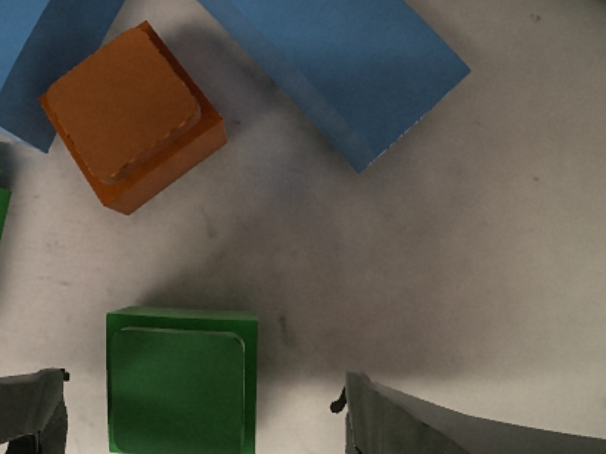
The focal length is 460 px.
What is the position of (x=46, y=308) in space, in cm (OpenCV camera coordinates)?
(-6.5, 2.2, 10.6)

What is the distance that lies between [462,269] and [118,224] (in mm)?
89

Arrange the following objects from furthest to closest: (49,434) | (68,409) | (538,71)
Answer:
1. (538,71)
2. (68,409)
3. (49,434)

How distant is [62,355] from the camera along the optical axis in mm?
105

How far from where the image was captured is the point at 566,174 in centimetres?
12.3

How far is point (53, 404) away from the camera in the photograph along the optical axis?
0.072 m

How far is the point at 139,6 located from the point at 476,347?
0.132 m

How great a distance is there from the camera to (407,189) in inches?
4.63

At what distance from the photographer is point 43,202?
0.108 meters

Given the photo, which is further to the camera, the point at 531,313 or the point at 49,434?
the point at 531,313

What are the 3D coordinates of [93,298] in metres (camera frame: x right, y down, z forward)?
(-0.052, 0.019, 0.107)

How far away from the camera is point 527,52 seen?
125 mm

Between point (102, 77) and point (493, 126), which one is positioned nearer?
point (102, 77)

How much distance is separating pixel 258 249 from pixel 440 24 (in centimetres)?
8.3

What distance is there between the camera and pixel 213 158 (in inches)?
4.46

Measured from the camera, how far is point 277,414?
0.110 meters
